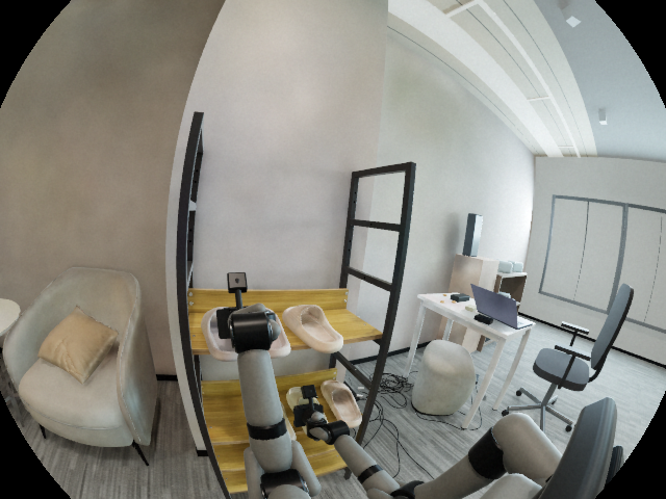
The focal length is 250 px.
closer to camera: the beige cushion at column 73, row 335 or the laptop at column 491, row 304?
the beige cushion
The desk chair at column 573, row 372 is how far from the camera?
93.4 cm
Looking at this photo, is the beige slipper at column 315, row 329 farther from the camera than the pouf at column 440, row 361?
nope
